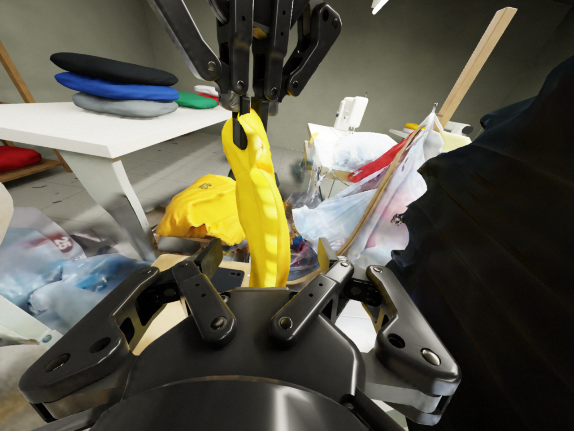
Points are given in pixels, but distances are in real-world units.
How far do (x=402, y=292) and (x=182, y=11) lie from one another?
177 mm

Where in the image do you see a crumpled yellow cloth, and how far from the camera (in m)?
(263, 242), 0.143 m

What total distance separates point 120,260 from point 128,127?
61.4 centimetres

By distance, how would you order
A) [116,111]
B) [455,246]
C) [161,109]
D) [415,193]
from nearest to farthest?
[455,246], [415,193], [116,111], [161,109]

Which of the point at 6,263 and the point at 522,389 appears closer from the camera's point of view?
the point at 522,389

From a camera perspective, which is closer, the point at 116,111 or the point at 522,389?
the point at 522,389

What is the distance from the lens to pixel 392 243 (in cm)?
52.6

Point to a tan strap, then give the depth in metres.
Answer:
(359,226), 0.551 metres

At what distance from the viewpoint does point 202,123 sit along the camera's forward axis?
1.032 m

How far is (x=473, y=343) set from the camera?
0.139 meters

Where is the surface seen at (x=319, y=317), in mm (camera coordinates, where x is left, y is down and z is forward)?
(-14, 45, 77)

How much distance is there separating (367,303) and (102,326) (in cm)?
12.9

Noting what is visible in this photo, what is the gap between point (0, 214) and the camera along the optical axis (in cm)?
12.1

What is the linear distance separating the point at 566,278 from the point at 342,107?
1.592m

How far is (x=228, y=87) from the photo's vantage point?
0.117 metres

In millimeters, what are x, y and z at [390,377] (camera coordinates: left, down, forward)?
(-37, 58, 62)

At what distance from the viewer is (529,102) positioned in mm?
166

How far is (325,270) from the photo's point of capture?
0.127m

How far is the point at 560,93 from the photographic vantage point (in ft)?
0.363
